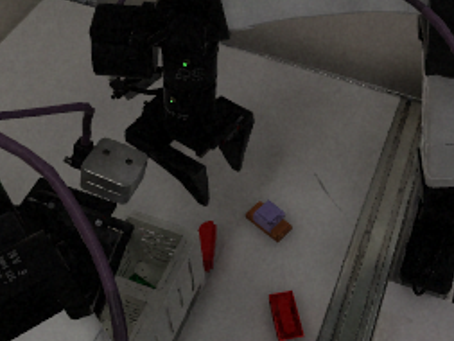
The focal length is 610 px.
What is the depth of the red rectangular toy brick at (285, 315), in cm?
78.8
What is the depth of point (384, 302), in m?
0.817
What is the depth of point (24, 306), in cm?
30.3
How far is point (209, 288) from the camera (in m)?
0.824
